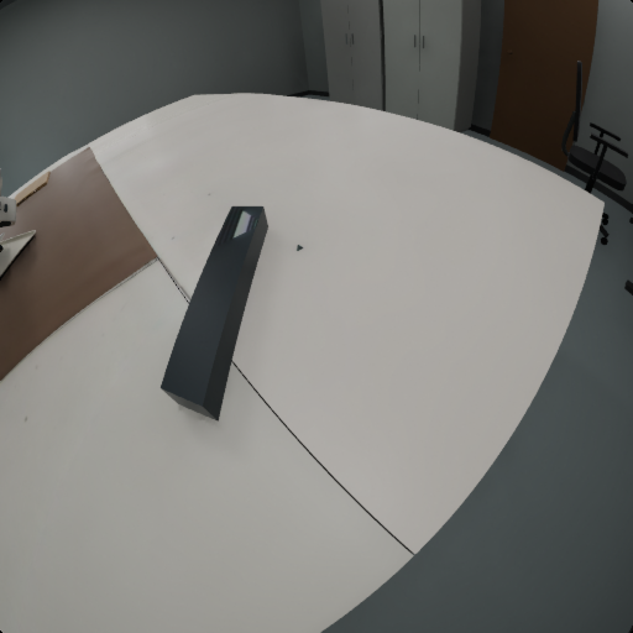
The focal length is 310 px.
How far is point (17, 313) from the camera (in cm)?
38.2
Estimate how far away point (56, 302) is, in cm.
38.2
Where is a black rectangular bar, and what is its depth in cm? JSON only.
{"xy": [207, 377], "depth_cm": 24.7}
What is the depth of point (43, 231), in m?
0.579
